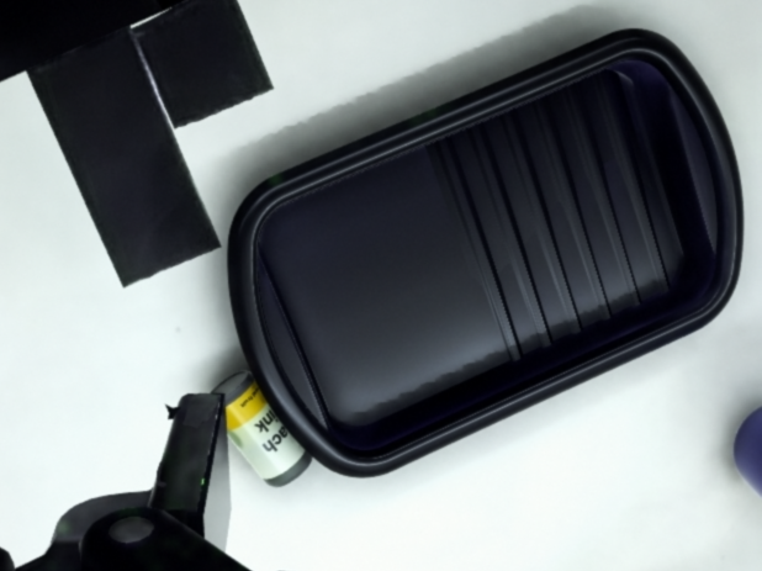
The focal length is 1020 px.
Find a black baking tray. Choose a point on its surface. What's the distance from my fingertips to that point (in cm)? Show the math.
Where the fingertips would meet: at (483, 411), depth ≈ 17.3 cm
Black baking tray: at (583, 238), depth ≈ 51.7 cm
Forward = object depth − fingertip depth = 51.7 − 17.3 = 34.4 cm
Right of the fingertips ≈ 11.6 cm
Down from the fingertips ≈ -6.2 cm
Straight-line distance = √(forward² + right² + down²) = √(34.4² + 11.6² + (-6.2)²) = 36.8 cm
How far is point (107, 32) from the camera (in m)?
1.159
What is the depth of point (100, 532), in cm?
11.6
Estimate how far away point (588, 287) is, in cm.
52.4
